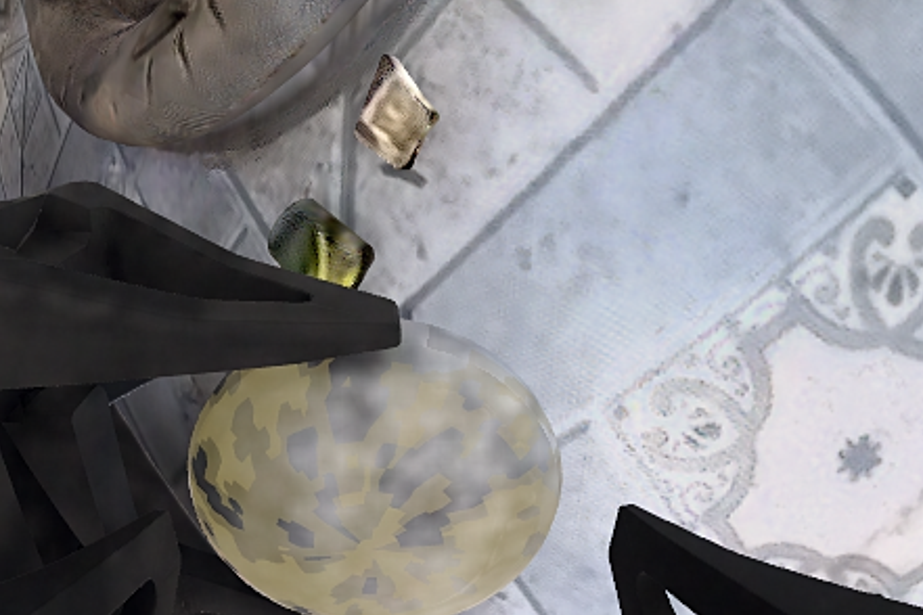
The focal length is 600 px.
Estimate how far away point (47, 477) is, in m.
0.12
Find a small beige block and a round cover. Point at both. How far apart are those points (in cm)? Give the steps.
Small beige block: pixel (411, 118), depth ≈ 25.7 cm
Round cover: pixel (344, 442), depth ≈ 9.6 cm
Offset across the image ≈ 9.9 cm
Depth offset = 25.7 - 9.6 = 16.1 cm
Straight-line distance = √(offset across the image² + depth offset²) = √(9.9² + 16.1²) = 18.9 cm
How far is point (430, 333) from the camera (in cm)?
10.3
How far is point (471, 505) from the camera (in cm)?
10.0
